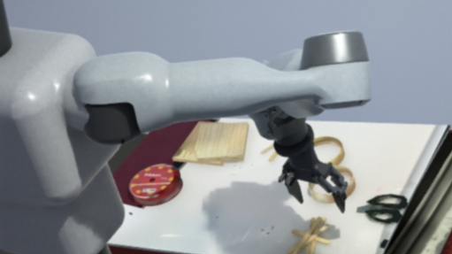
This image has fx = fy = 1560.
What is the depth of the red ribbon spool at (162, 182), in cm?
309.0
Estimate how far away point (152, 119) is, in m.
2.328
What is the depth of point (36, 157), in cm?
237.4
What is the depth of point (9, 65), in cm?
238.3
